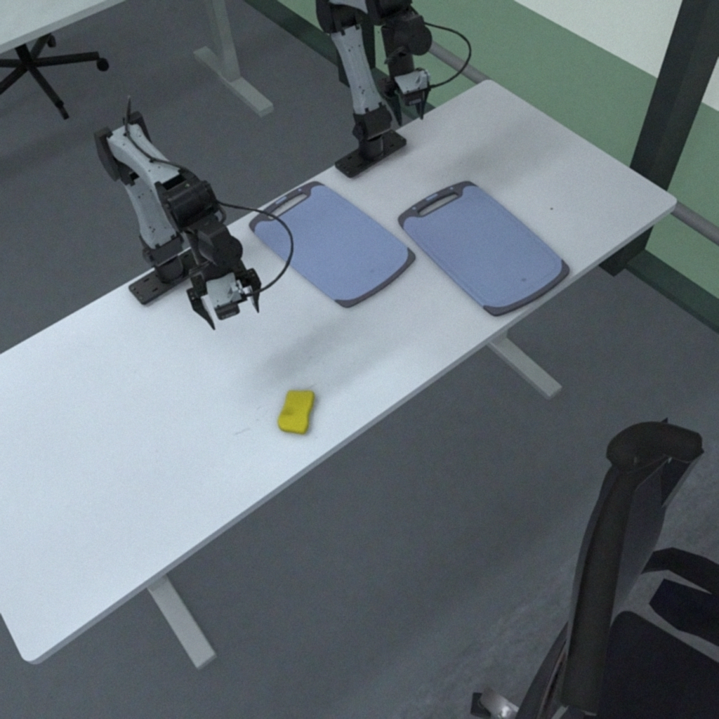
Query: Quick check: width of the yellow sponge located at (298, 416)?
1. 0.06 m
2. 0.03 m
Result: 1.
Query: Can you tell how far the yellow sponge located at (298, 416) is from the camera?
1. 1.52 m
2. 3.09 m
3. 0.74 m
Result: 1.
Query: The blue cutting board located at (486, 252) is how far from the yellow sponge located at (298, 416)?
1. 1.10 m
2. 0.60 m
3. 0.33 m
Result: 2.
